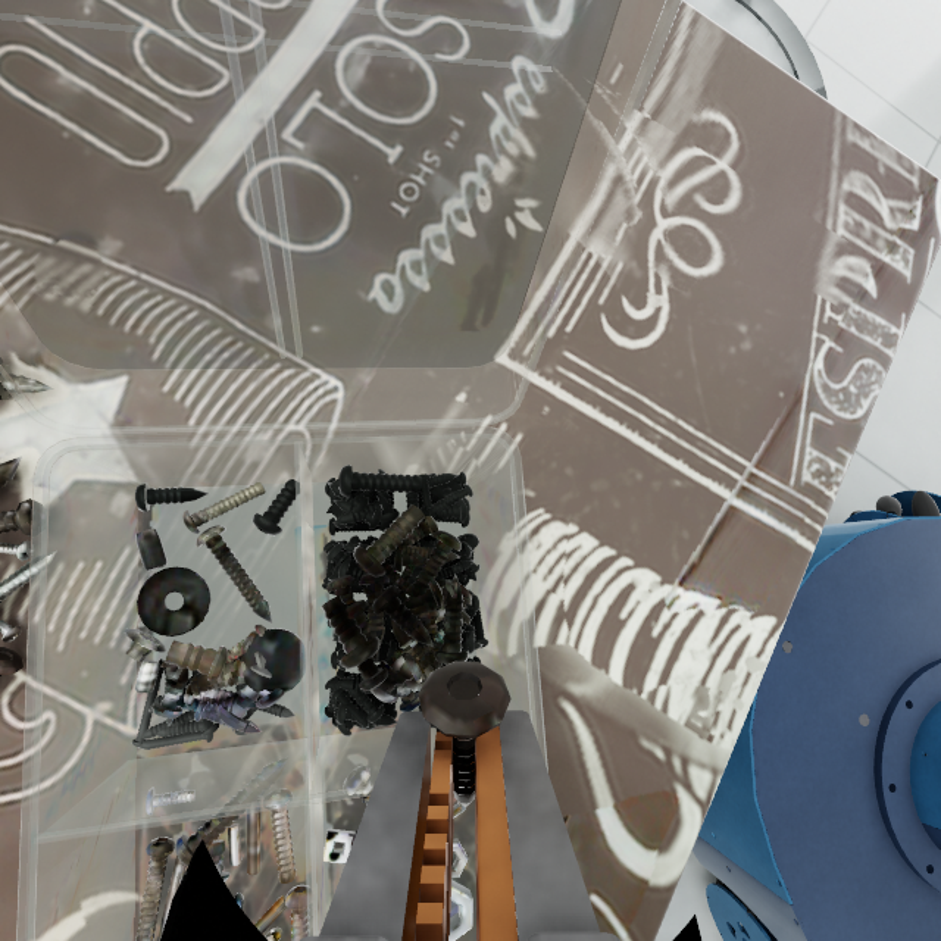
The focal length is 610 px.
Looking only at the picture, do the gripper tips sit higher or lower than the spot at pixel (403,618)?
lower
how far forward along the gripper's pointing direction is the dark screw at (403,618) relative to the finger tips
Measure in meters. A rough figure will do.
0.05
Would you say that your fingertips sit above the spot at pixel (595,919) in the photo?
yes
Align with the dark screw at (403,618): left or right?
left
